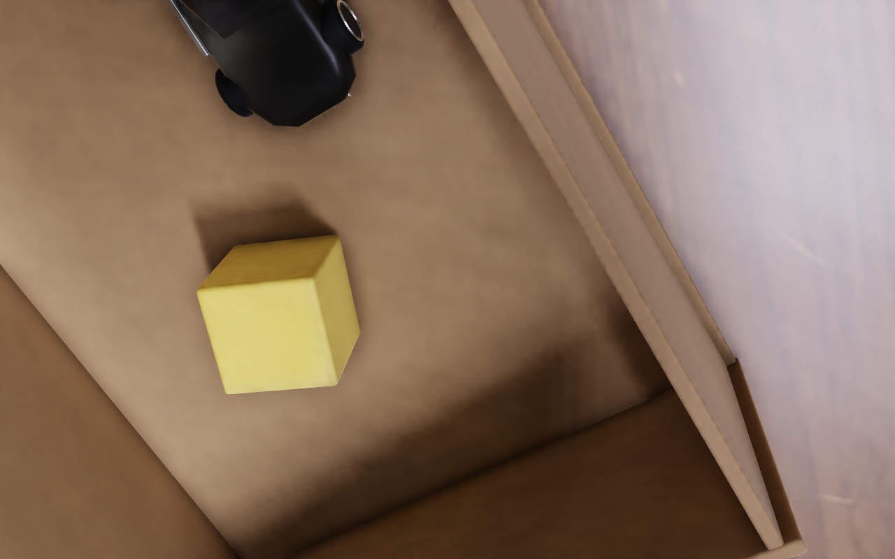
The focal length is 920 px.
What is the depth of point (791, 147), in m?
0.20
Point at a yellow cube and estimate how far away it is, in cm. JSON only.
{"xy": [282, 299], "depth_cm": 19.2}
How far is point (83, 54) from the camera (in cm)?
20.2
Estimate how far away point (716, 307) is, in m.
0.21
